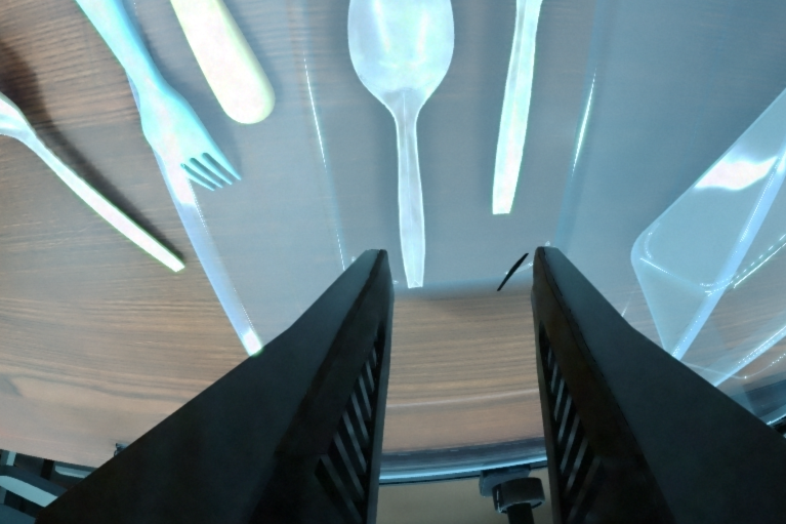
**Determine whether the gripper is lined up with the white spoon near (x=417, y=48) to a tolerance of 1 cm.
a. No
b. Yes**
a

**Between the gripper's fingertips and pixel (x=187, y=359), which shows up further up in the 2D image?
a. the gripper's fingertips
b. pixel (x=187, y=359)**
a

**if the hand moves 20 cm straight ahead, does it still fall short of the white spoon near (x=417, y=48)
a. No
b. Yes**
a

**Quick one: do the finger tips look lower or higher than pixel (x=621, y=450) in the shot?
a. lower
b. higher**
b

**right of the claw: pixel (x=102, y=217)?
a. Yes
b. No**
b

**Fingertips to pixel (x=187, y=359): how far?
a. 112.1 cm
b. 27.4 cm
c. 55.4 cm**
b

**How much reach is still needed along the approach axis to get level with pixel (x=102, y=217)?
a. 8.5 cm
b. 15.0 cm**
a

